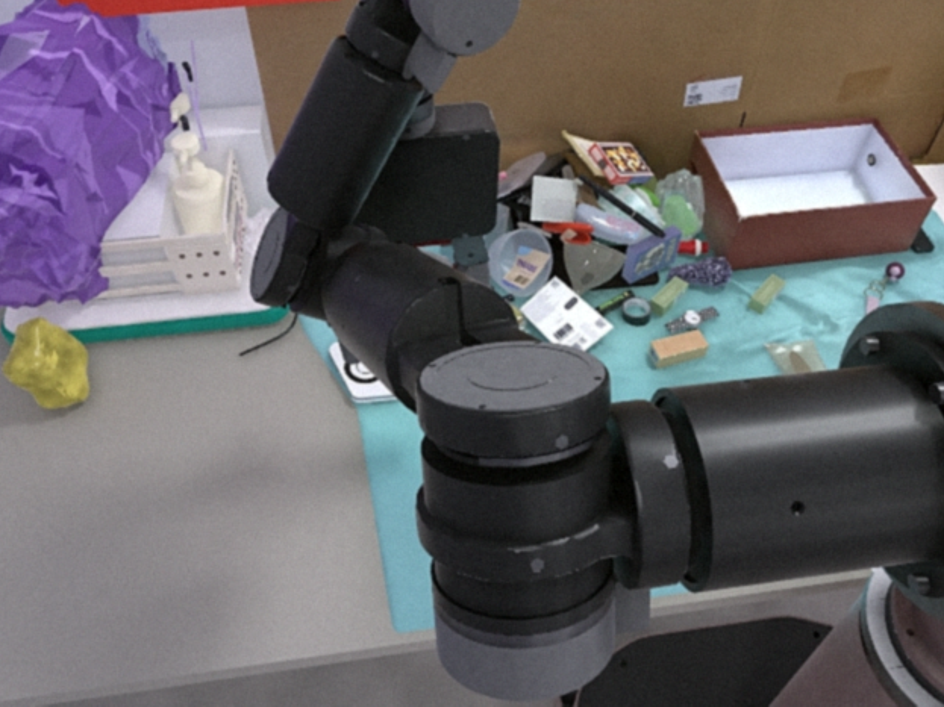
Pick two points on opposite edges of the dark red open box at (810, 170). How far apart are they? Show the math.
Physical size ≈ 20.9 cm
Endpoints: (806, 122), (819, 260)
Apparent size = √((819 - 806)² + (260 - 122)²) = 139 px
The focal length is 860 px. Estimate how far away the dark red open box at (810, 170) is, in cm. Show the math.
Distance = focal length × physical size / apparent size = 860 × 20.9 / 139 = 129.3 cm
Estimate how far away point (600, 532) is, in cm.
39.7
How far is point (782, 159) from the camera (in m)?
1.300
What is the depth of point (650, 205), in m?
1.173
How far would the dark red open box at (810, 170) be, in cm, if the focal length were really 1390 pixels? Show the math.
Distance = focal length × physical size / apparent size = 1390 × 20.9 / 139 = 209.0 cm
